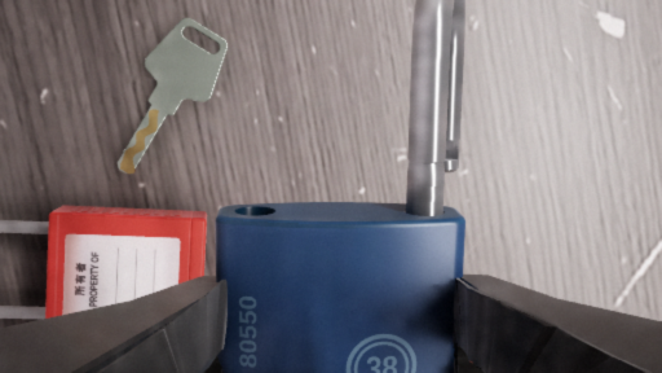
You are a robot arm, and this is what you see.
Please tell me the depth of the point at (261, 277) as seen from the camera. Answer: Approx. 11.5cm
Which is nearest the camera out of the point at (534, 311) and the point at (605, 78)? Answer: The point at (534, 311)
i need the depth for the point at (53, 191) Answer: Approx. 24.6cm
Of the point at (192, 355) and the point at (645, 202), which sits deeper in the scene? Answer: The point at (645, 202)
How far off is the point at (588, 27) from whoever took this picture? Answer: Approx. 26.8cm
